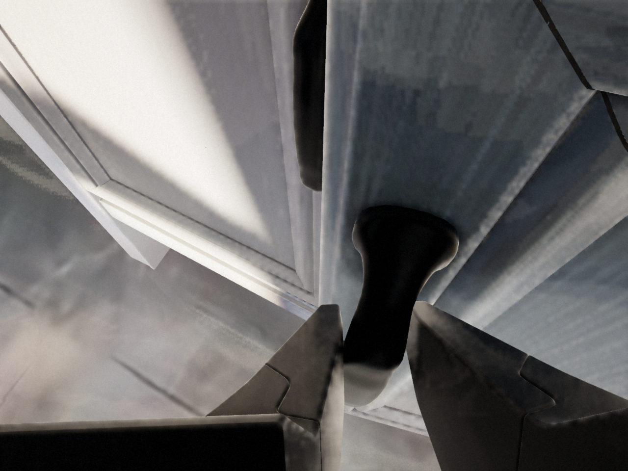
What margin of depth does the spot at pixel (296, 282) have over the spot at pixel (485, 187) in cm?
35
Which one is less deep in the scene, the spot at pixel (310, 14) or the spot at pixel (479, 160)?
spot at pixel (479, 160)
What distance is the spot at pixel (586, 209) from the camera at in cm?
7
